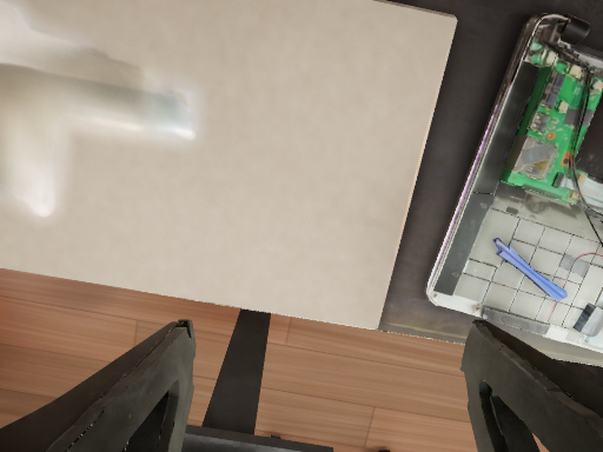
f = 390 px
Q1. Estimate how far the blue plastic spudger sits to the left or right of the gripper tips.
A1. 179 millimetres right

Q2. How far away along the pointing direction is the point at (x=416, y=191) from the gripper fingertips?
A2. 233 millimetres

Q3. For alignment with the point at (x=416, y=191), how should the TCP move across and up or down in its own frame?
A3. 83 millimetres right, 62 millimetres down

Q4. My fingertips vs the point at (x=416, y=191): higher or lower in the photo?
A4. lower

